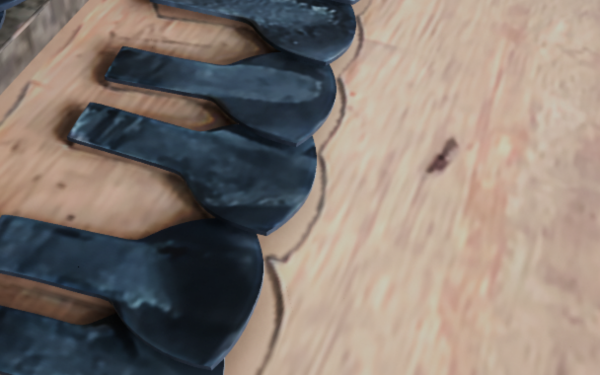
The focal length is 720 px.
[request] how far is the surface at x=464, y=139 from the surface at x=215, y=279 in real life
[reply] Roughly 10.7 cm.
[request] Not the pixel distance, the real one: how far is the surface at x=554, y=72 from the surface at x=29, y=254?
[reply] Best guess: 20.4 cm.
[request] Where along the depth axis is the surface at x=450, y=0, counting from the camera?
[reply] Depth: 31.3 cm.
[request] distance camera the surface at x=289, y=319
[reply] 20.5 cm.
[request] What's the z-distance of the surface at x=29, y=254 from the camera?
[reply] I'd say 20.9 cm.
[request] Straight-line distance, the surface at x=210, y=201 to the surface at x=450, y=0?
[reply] Roughly 15.3 cm.
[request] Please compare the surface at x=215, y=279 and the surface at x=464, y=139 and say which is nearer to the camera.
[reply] The surface at x=215, y=279 is nearer.
